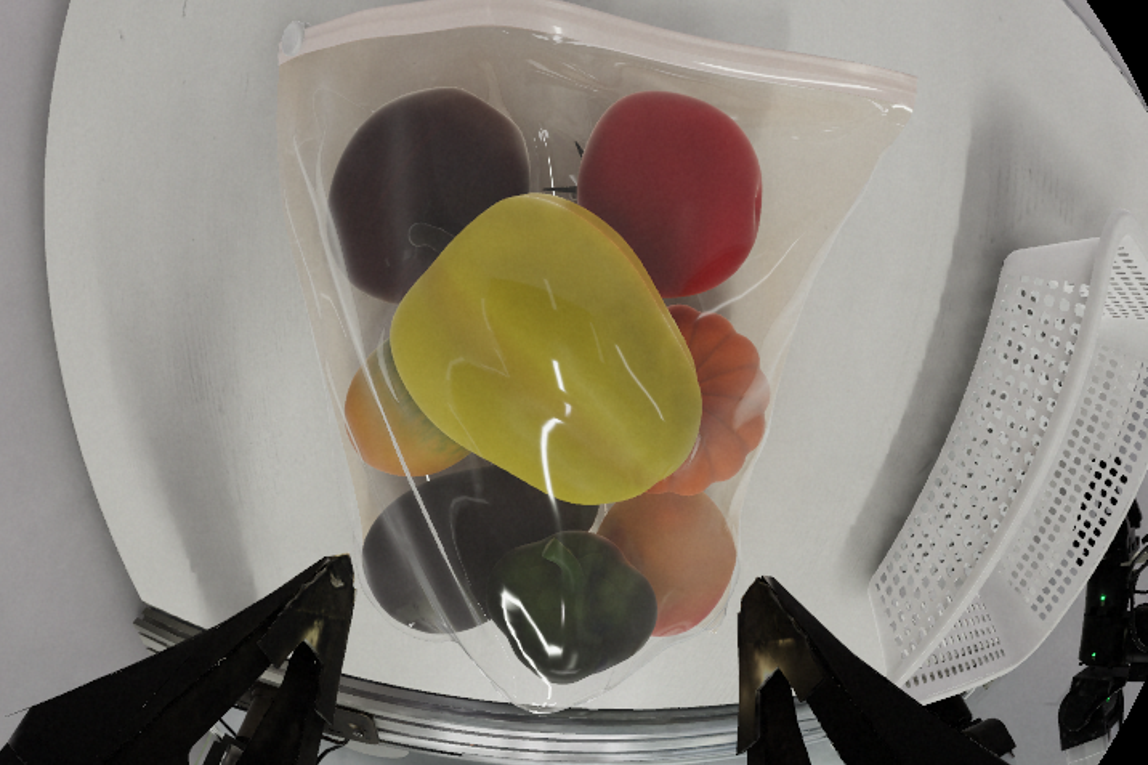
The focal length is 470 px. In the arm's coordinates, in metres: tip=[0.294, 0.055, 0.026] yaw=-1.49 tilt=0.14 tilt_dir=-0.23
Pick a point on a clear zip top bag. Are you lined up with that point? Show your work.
Clear zip top bag: pixel (550, 278)
Going straight down, the gripper lands at: (544, 526)
Gap right in the picture: about -0.001 m
Gap up in the picture: about 0.063 m
Picture right, in the arm's axes = (cos(yaw), sin(yaw)) = (cos(-1.49), sin(-1.49)) = (0.081, -0.997)
Picture up, in the arm's axes = (-sin(yaw), cos(yaw)) = (0.997, 0.081)
Move = gap right * picture right + gap up * picture up = -0.001 * (0.081, -0.997) + 0.063 * (0.997, 0.081) = (0.063, 0.006) m
Goal = tip + move = (0.294, 0.055) + (0.063, 0.006) = (0.357, 0.061) m
Distance to move = sqrt(0.063^2 + 0.006^2) = 0.063 m
Lined up (within 0.02 m)? 0.063 >= 0.02, so no
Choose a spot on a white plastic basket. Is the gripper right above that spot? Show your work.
White plastic basket: pixel (1052, 292)
Going straight down, the gripper lands at: (544, 526)
Gap right in the picture: about 0.277 m
Gap up in the picture: about 0.083 m
Picture right, in the arm's axes = (cos(yaw), sin(yaw)) = (cos(-1.49), sin(-1.49)) = (0.081, -0.997)
Picture up, in the arm's axes = (-sin(yaw), cos(yaw)) = (0.997, 0.081)
Move = gap right * picture right + gap up * picture up = 0.277 * (0.081, -0.997) + 0.083 * (0.997, 0.081) = (0.105, -0.269) m
Goal = tip + move = (0.294, 0.055) + (0.105, -0.269) = (0.399, -0.214) m
Distance to move = sqrt(0.105^2 + (-0.269)^2) = 0.289 m
Lined up (within 0.02 m)? 0.289 >= 0.02, so no
